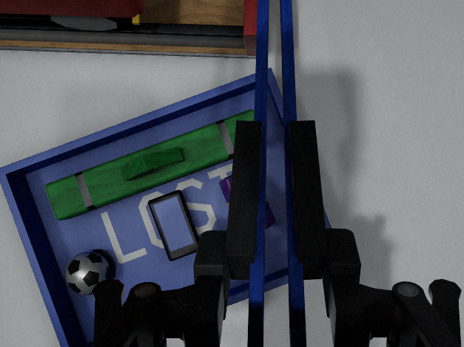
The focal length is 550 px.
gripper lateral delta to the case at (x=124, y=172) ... 7 centimeters left
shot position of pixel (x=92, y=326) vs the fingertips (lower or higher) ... lower
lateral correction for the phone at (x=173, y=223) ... left
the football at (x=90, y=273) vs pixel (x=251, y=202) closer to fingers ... pixel (x=251, y=202)
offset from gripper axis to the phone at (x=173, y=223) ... 5 centimeters left / 5 centimeters down
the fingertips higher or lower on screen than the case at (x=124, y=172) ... lower
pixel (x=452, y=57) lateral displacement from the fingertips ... 10 centimeters right
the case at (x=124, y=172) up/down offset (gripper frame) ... 2 centimeters down
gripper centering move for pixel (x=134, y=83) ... 8 centimeters left; 1 centimeter up
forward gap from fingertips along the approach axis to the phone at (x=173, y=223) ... 12 centimeters
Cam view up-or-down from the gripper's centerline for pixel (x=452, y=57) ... up
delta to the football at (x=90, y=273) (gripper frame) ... 9 centimeters left / 7 centimeters down / 9 centimeters forward
